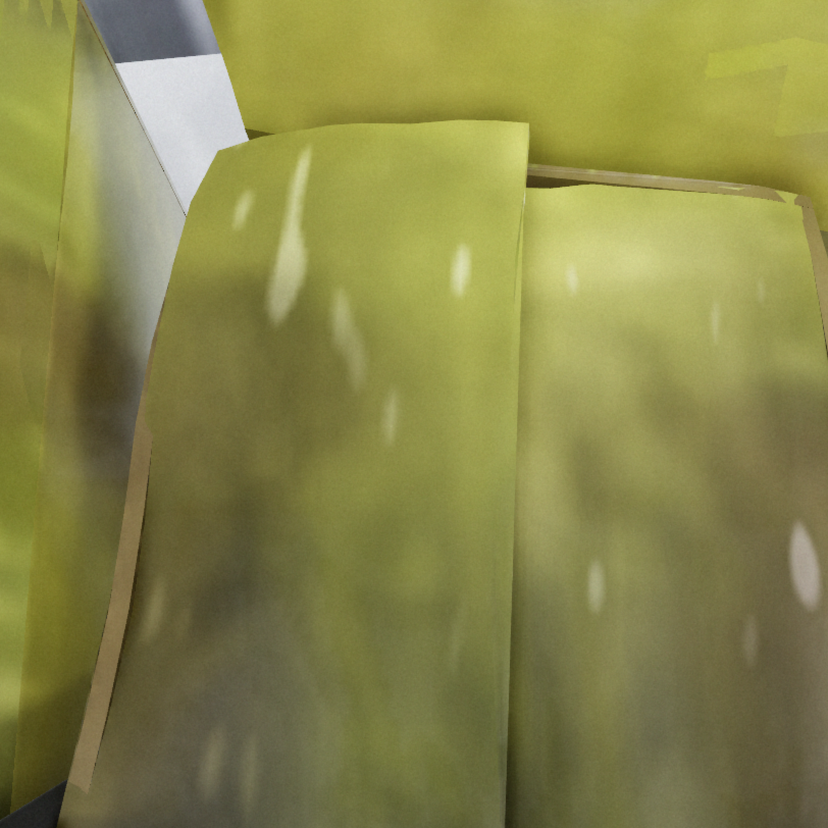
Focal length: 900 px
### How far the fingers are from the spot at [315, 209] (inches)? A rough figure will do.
Roughly 3 inches

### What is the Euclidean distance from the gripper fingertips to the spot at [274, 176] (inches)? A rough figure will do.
Roughly 4 inches

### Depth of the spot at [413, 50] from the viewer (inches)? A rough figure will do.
Roughly 5 inches

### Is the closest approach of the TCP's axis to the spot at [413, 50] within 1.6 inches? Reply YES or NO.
NO

